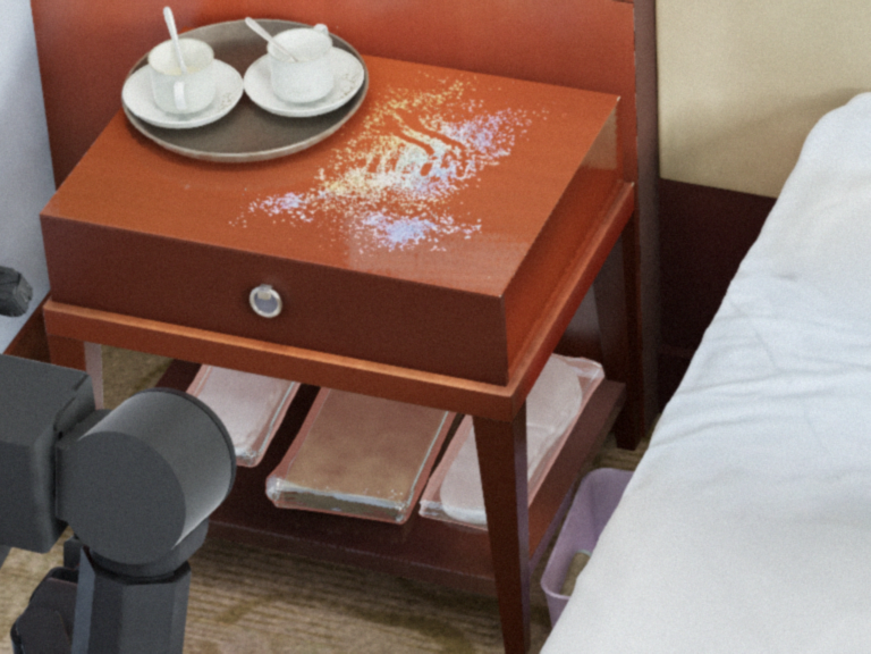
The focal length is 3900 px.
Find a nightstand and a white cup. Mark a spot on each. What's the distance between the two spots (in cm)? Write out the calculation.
Nightstand: at (77, 258), depth ≈ 423.0 cm
White cup: at (166, 78), depth ≈ 428.9 cm
Difference in the image plane ≈ 21.9 cm
Depth difference = 428.9 - 423.0 = 5.9 cm
Distance = sqrt(difference in the image plane^2 + depth difference^2) = sqrt(21.9^2 + 5.9^2) = 22.7 cm
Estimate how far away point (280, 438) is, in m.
4.49
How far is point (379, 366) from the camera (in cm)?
414.7
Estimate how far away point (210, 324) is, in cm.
421.2
